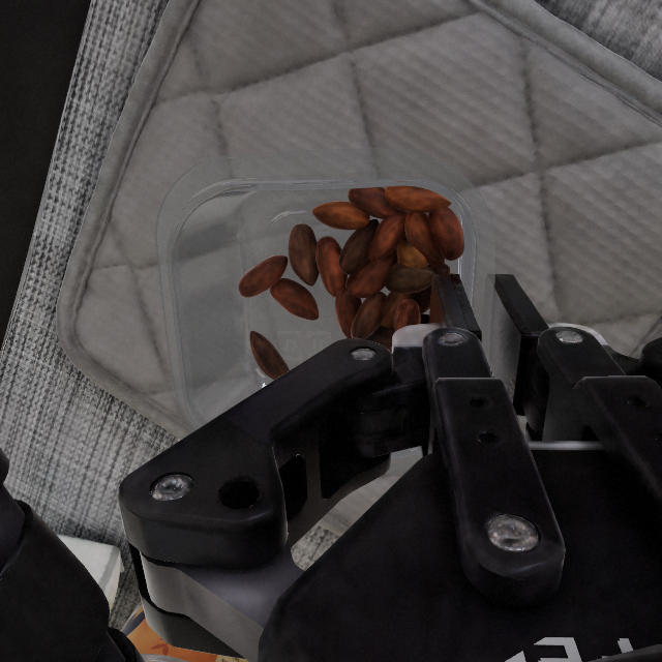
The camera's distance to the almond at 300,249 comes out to one hundred eighty-one millimetres.
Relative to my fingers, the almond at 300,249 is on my left.
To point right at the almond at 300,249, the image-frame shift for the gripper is up.
